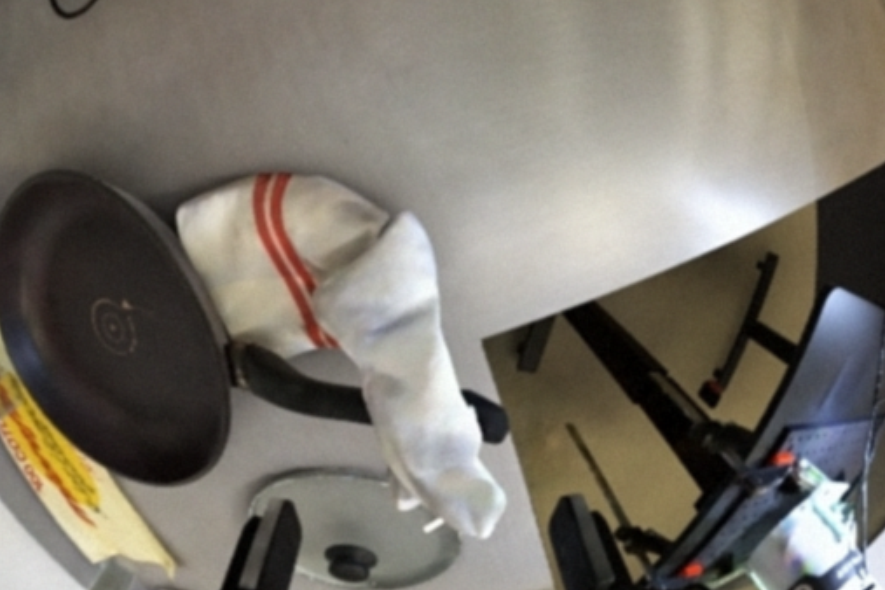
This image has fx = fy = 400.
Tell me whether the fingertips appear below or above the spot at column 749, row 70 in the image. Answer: Below
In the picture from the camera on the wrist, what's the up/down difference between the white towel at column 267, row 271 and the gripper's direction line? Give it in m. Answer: Up: 0.029 m
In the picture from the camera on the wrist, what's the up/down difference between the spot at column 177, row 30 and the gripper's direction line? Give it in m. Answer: Up: 0.218 m
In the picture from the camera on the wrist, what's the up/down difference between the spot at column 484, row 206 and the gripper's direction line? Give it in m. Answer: Up: 0.068 m
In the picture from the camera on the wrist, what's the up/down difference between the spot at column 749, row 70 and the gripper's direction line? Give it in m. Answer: Up: 0.208 m
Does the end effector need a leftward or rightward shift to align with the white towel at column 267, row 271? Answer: Left
